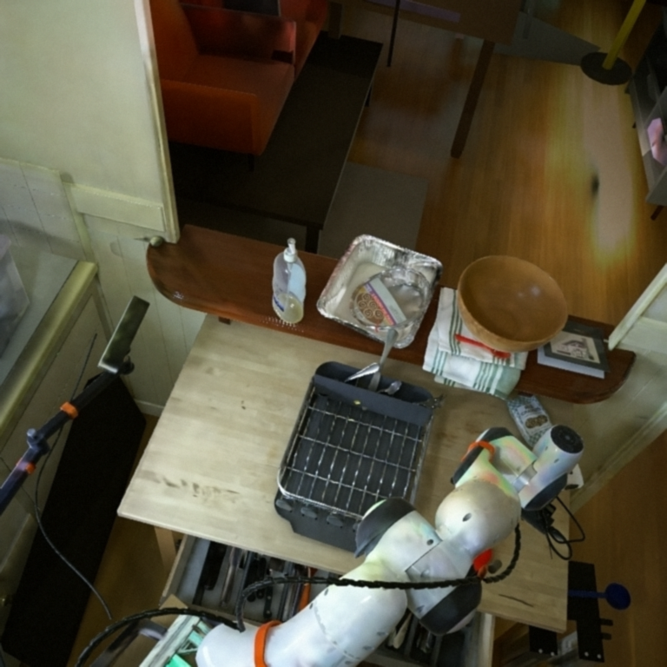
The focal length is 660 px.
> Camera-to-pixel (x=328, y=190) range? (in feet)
Approx. 10 feet.
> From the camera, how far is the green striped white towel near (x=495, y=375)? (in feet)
Approx. 6 feet.
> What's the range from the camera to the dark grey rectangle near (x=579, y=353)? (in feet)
Approx. 6 feet.
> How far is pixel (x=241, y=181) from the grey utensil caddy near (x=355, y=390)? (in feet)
Approx. 5 feet.
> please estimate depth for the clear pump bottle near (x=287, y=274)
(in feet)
Approx. 5 feet.
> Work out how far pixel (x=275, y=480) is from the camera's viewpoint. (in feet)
Approx. 5 feet.
